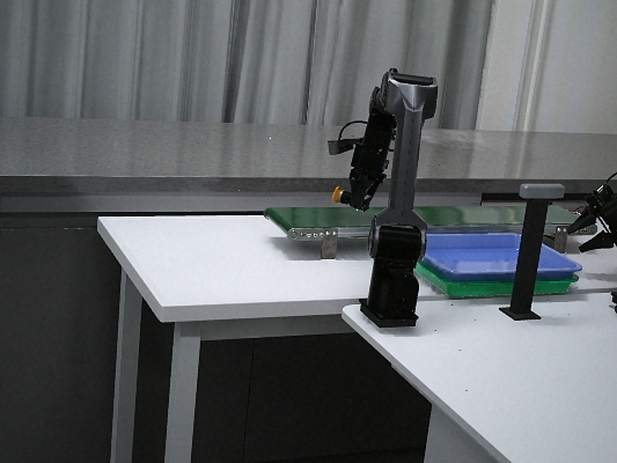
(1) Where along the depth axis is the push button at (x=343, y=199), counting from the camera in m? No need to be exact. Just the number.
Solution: 2.4
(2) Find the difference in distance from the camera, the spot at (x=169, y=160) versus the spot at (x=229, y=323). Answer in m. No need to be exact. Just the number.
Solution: 0.5
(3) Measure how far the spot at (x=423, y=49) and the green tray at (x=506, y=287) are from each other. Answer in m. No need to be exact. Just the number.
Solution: 1.3
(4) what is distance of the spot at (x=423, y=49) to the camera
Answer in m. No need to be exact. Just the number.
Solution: 3.4
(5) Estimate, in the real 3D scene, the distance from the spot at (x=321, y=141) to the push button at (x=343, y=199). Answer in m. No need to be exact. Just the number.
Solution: 0.7
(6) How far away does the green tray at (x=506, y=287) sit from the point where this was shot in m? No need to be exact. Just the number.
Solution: 2.2
